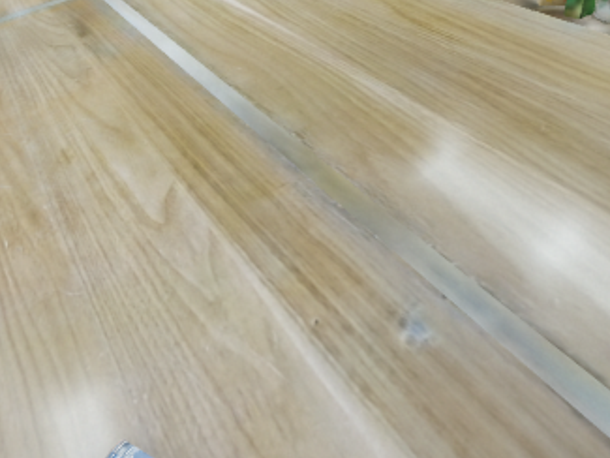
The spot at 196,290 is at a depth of 283 mm.
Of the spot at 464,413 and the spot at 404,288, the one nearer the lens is the spot at 464,413.
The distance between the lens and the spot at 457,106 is 378 mm.
